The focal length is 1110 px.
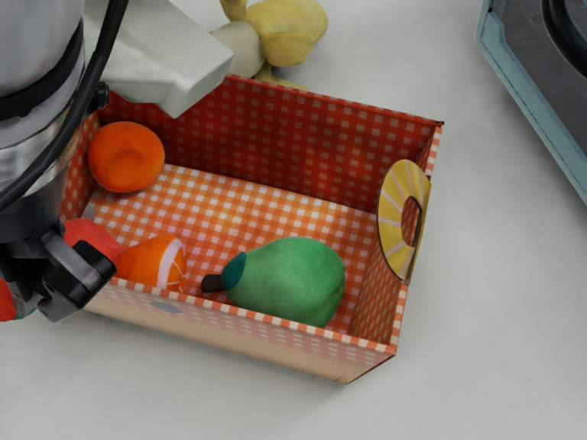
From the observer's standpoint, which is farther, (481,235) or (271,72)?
(271,72)

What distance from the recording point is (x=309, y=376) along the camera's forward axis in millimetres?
737

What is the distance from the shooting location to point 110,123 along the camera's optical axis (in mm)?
804

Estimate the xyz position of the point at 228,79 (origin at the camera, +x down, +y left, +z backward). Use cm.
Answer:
(-9.5, 4.4, -75.2)

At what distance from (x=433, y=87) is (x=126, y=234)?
0.273m

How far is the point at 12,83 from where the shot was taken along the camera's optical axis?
0.359m

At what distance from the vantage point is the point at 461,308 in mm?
769

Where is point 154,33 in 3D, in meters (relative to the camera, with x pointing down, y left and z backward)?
(-0.080, 0.060, -0.477)

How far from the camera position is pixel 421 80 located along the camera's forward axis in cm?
88.4

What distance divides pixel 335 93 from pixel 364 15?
0.089 m

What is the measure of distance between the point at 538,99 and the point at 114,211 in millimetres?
315

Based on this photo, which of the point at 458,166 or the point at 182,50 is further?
the point at 458,166

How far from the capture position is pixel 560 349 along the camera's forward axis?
29.68 inches

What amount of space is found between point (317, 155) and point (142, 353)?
0.181 meters

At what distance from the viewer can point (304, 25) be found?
2.806 ft

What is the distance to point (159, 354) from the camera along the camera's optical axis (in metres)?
0.743

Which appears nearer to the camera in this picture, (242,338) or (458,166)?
(242,338)
